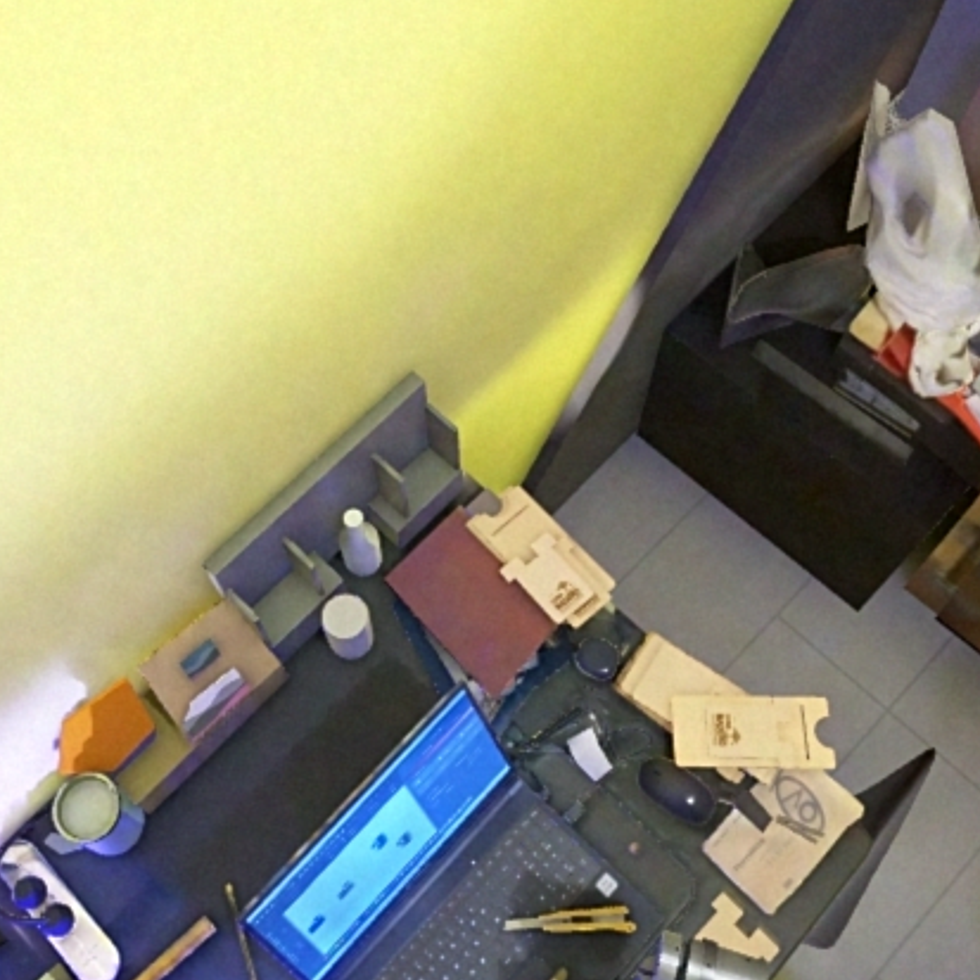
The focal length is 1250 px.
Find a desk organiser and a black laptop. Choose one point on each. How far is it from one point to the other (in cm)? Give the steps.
Desk organiser: at (404, 435), depth ≈ 167.6 cm
Black laptop: at (385, 917), depth ≈ 153.0 cm
Gap across the image ≈ 58.3 cm
Depth gap = 167.6 - 153.0 = 14.6 cm
Total distance = √(gap across the image² + depth gap²) = √(58.3² + 14.6²) = 60.1 cm
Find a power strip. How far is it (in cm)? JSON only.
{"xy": [20, 862], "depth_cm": 159.8}
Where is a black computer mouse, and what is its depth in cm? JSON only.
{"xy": [658, 781], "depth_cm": 158.1}
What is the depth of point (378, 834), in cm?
145.6
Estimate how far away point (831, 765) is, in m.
1.558
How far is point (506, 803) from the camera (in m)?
1.584
